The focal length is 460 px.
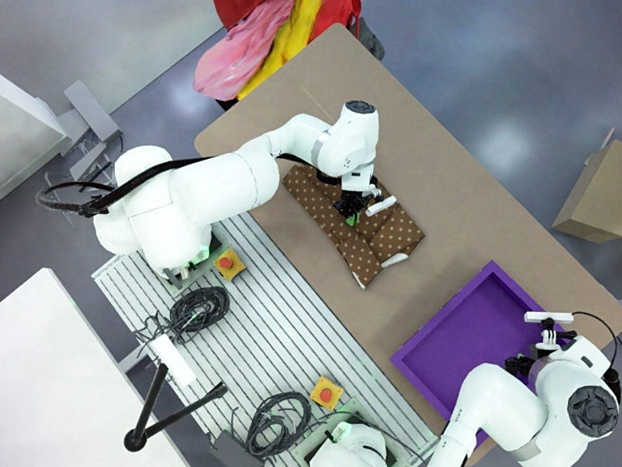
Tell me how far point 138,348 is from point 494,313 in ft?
5.29

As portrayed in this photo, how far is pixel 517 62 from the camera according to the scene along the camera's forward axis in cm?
228.7

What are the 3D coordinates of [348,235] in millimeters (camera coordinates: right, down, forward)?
(105, 6, 1292)

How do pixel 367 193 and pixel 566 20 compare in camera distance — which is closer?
pixel 367 193

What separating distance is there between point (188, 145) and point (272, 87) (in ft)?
3.47

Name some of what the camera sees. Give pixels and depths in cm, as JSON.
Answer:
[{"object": "emergency stop button", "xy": [320, 395], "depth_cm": 128.7}, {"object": "pink shirt", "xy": [216, 74], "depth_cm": 190.5}]

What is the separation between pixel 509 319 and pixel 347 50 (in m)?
0.92

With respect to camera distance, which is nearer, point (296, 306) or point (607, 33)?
point (296, 306)

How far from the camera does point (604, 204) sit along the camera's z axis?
1.93 m

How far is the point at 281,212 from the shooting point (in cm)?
135.4

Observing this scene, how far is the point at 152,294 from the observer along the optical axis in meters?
1.48

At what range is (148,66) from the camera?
245.1 cm

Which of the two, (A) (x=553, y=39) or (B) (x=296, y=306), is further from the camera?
(A) (x=553, y=39)

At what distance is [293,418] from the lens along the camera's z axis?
54.23 inches

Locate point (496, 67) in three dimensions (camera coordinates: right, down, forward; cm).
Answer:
(91.9, -81.9, 229.1)

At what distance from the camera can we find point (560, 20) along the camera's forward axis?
2307 mm

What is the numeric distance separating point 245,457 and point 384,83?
117.4 centimetres

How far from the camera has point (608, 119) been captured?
7.216 ft
